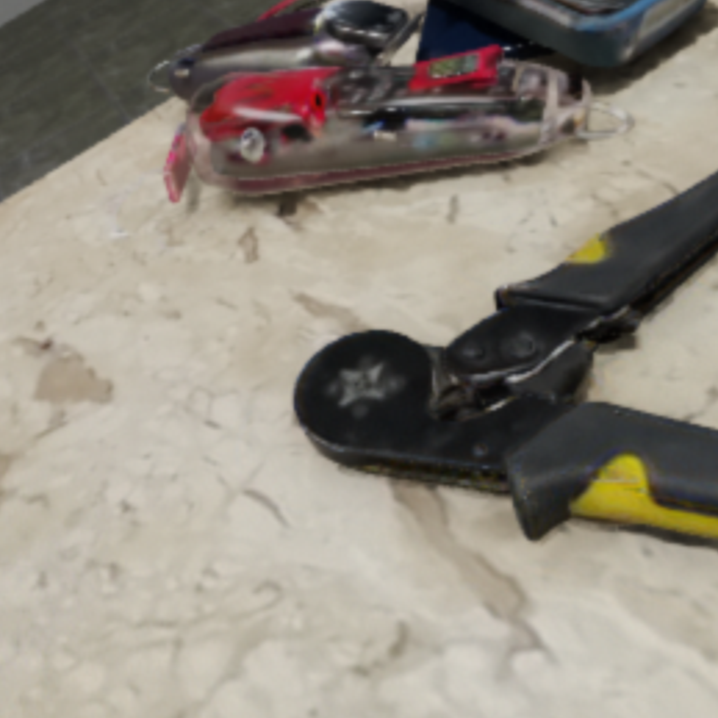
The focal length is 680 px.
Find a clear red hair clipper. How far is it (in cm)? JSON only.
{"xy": [378, 134], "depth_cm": 23.6}
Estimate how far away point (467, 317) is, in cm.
21.1
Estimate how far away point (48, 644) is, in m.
0.19
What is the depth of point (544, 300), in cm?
18.2
